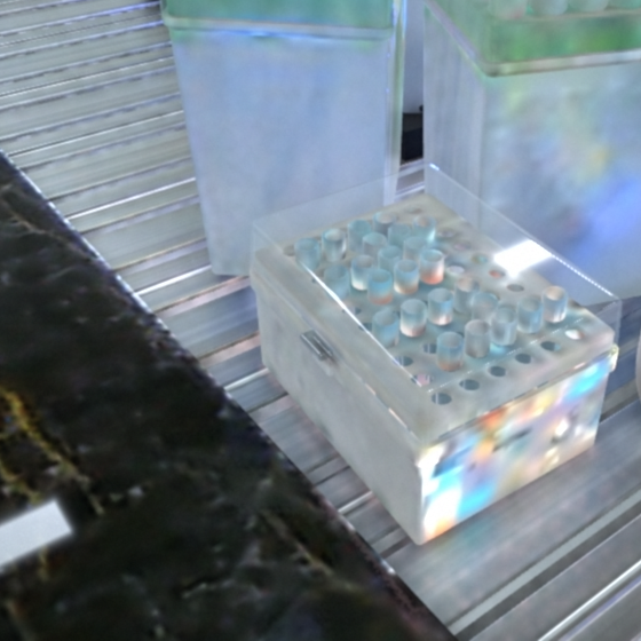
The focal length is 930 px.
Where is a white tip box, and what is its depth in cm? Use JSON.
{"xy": [515, 334], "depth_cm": 29.3}
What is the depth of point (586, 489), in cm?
33.5
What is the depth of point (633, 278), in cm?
42.3
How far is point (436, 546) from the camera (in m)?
0.312
